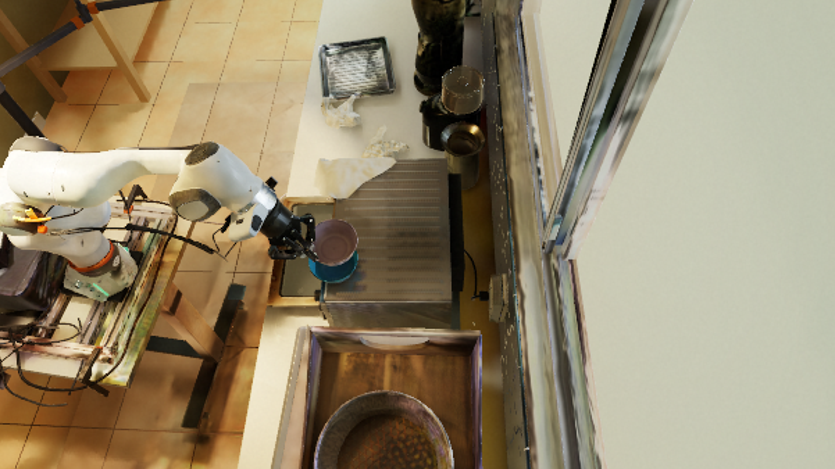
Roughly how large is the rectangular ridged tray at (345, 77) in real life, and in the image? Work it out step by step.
Real span: about 21.3 cm
Edge pixels: (326, 74), (384, 65)
Apparent span = sqrt((384 - 326)^2 + (74 - 65)^2) = 59 px
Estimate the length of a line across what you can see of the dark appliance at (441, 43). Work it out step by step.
Real span: about 14.6 cm
Edge pixels: (418, 43), (462, 43)
Apparent span = 462 - 418 = 44 px
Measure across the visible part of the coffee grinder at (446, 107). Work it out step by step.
Real span: about 18.6 cm
Edge pixels: (419, 106), (480, 110)
Apparent span = sqrt((480 - 419)^2 + (110 - 106)^2) = 61 px
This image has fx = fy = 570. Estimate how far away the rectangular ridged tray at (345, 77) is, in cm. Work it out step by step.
Distance = focal length * real span / apparent span = 570 * 21.3 / 59 = 205.8 cm
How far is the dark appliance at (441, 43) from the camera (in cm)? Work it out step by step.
Distance = focal length * real span / apparent span = 570 * 14.6 / 44 = 189.1 cm
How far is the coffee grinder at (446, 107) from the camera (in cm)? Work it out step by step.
Distance = focal length * real span / apparent span = 570 * 18.6 / 61 = 173.8 cm
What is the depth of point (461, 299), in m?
1.58
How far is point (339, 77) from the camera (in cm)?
207.3
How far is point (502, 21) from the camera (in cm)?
171.5
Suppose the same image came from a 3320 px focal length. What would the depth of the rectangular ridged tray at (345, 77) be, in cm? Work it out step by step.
Distance = focal length * real span / apparent span = 3320 * 21.3 / 59 = 1198.6 cm
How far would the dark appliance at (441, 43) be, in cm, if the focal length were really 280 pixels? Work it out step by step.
Distance = focal length * real span / apparent span = 280 * 14.6 / 44 = 92.9 cm
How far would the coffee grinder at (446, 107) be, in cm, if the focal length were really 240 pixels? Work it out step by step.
Distance = focal length * real span / apparent span = 240 * 18.6 / 61 = 73.2 cm
